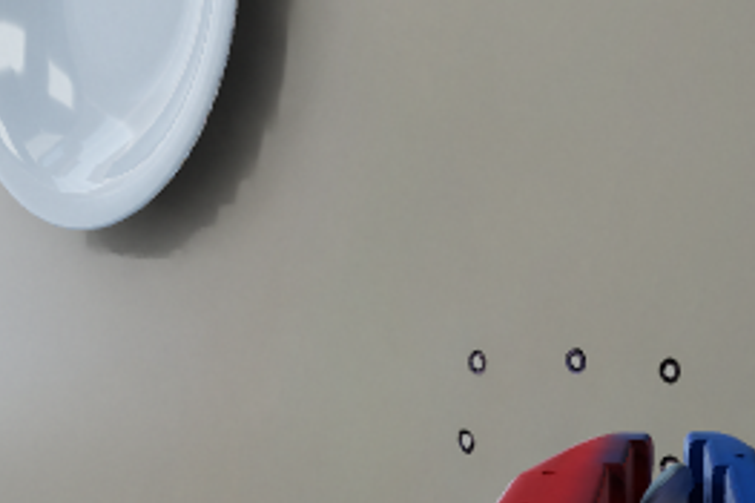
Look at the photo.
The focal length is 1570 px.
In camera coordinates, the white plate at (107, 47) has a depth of 55.0cm.
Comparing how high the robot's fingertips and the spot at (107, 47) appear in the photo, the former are lower.
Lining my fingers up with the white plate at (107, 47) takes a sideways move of 16.4cm left.
